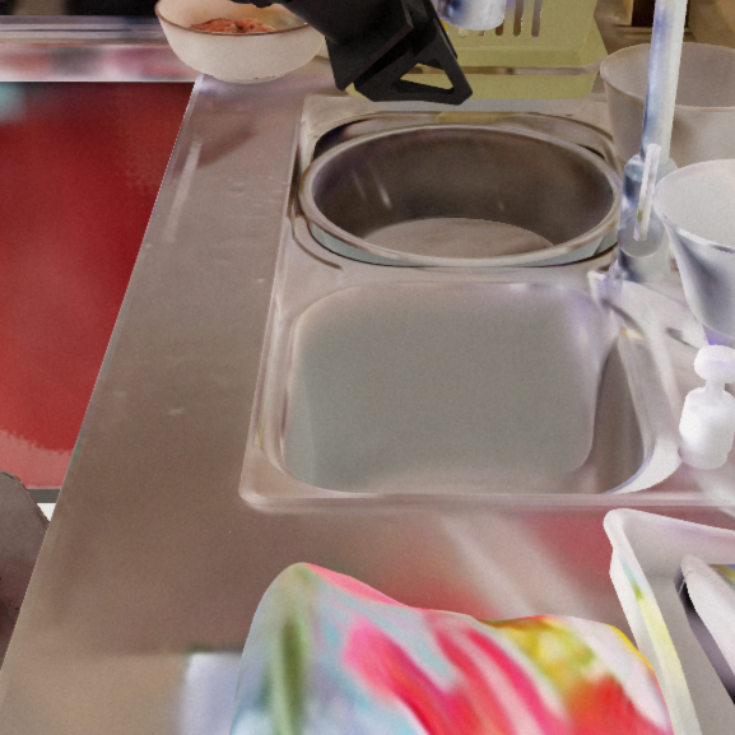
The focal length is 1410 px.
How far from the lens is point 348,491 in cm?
121.2

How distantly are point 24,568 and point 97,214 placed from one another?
0.450 metres

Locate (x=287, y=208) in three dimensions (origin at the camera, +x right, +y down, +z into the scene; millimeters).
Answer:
(-73, -145, 1283)

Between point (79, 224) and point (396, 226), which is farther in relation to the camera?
point (79, 224)

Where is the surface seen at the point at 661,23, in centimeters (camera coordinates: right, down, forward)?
(22.2, -25.9, 105.6)

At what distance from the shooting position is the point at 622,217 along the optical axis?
3.692 ft

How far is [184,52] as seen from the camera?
151.6cm

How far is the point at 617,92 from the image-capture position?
4.291 ft

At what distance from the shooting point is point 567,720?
26.35 inches

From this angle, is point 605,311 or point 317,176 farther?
point 317,176

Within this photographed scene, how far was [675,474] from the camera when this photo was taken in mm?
938

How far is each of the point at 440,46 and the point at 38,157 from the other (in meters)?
0.941

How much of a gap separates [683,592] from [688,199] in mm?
456

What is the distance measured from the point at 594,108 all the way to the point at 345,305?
0.458m

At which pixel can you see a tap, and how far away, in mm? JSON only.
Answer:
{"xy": [466, 4], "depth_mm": 1127}

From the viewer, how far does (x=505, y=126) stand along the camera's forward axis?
4.827 feet

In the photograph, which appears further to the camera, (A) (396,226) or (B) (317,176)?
(A) (396,226)

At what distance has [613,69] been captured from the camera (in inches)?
54.29
